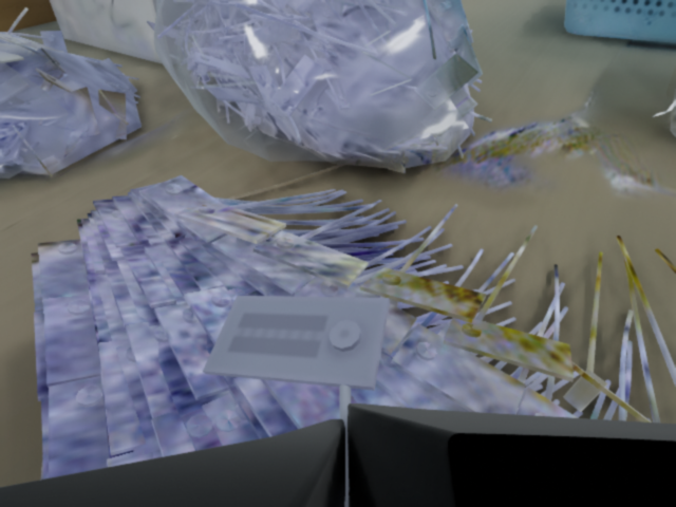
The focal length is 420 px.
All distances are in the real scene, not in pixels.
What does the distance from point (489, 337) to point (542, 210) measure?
0.192m

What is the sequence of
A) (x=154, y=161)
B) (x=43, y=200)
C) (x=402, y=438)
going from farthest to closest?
1. (x=154, y=161)
2. (x=43, y=200)
3. (x=402, y=438)

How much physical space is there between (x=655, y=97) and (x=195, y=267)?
524 millimetres

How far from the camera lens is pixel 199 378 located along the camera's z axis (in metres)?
0.122

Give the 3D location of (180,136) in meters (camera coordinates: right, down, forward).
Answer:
(-0.142, -0.105, 0.377)

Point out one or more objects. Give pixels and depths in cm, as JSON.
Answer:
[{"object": "loose white tag", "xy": [319, 327], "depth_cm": 9.0}]

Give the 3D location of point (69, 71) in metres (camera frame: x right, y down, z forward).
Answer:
(-0.230, -0.156, 0.359)

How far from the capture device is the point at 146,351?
0.128 meters

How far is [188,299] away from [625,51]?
26.98 inches

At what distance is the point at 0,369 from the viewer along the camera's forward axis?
200mm

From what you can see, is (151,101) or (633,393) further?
(151,101)

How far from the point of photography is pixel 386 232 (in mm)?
278

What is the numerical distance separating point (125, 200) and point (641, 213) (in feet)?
1.079

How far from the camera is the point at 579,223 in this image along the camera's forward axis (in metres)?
0.288

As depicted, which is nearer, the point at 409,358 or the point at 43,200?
the point at 409,358

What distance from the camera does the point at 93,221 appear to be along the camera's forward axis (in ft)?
0.593

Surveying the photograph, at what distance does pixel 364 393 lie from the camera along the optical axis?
0.126 metres

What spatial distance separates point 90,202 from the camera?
301 millimetres
